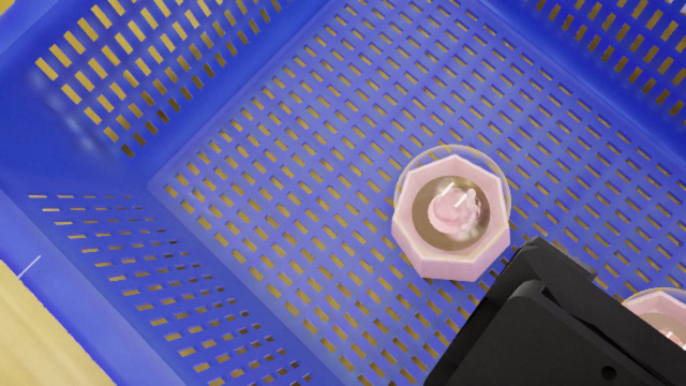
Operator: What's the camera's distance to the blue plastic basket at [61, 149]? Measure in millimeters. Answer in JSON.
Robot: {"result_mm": 343}
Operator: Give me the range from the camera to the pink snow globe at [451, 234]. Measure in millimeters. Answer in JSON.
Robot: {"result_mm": 317}
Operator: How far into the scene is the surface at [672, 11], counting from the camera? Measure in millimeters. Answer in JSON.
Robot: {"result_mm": 333}
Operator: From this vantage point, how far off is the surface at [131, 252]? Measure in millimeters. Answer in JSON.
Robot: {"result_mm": 323}
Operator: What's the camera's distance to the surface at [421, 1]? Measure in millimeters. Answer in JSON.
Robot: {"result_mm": 405}
